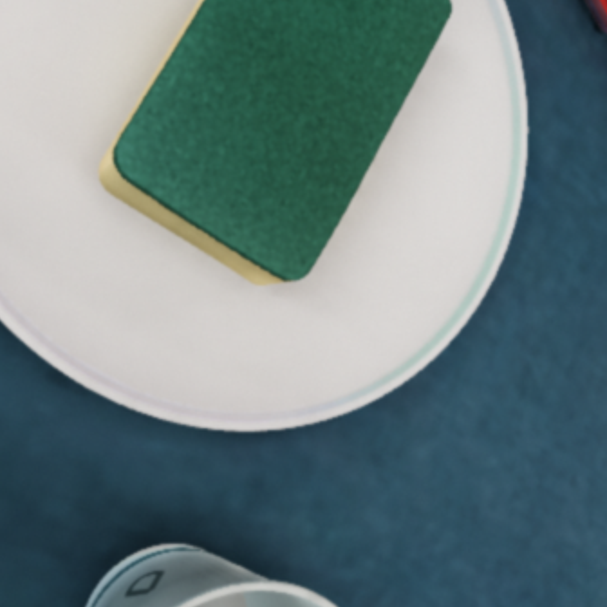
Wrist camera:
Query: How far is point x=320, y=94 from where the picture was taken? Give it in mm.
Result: 235 millimeters
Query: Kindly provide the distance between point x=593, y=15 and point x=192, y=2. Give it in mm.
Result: 165 millimeters
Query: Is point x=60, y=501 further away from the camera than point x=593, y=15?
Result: no
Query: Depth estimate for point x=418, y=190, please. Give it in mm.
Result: 283 millimeters
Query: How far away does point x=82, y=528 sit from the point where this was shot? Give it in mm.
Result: 241 millimeters
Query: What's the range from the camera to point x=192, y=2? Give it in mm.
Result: 254 millimeters
